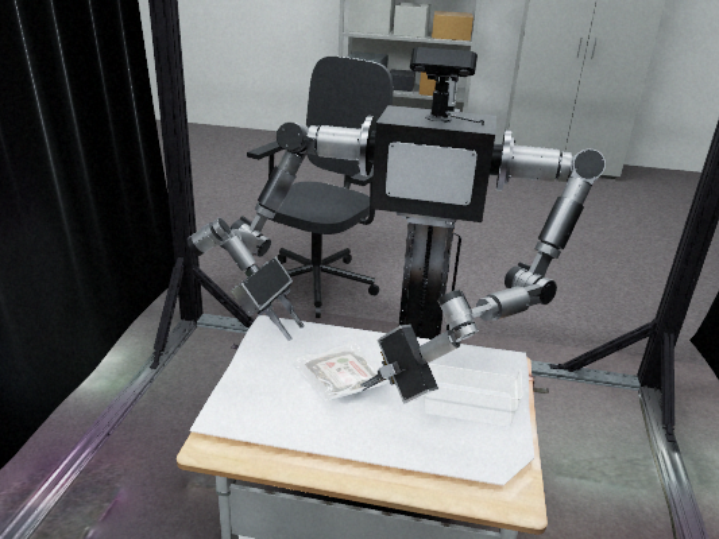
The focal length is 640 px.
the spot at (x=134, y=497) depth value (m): 2.1
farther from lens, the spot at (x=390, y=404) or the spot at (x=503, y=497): spot at (x=390, y=404)
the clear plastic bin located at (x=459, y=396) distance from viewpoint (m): 1.5
